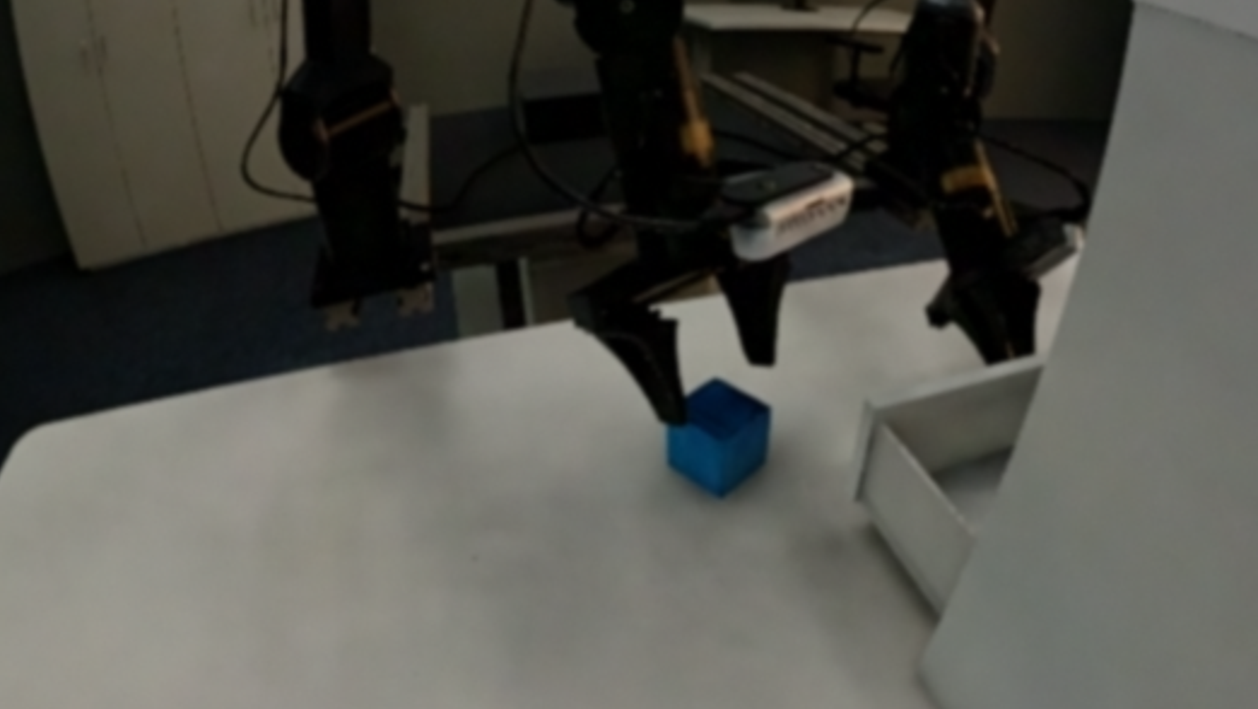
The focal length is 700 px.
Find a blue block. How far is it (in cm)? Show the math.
Pixel: (714, 423)
Endpoints: (691, 479), (749, 393)
Apparent size = √((749 - 691)² + (479 - 393)²) = 104 px
True size ≈ 6.9 cm
Depth = focal length × true size / apparent size = 700 × 6.9 / 104 = 46.4 cm
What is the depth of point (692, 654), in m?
0.350
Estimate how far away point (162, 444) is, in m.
0.457
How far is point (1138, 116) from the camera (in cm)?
16.3
